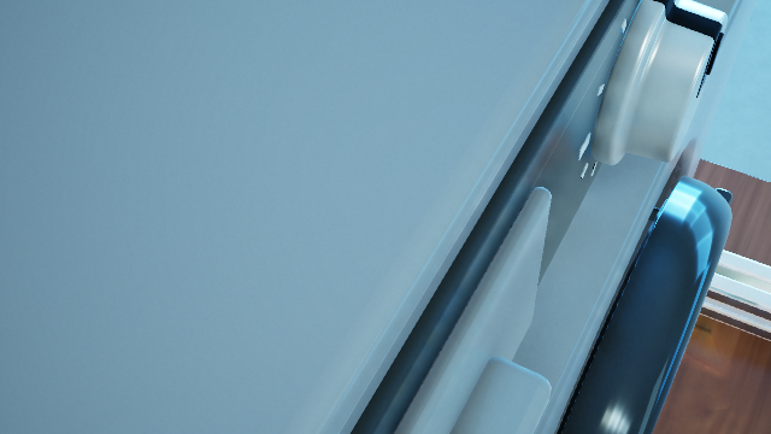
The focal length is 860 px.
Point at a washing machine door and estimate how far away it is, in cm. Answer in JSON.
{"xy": [617, 373], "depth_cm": 27.2}
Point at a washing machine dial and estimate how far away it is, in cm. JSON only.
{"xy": [640, 88], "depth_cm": 20.4}
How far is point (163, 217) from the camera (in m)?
0.13
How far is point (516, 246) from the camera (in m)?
0.16
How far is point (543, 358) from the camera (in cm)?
22.4
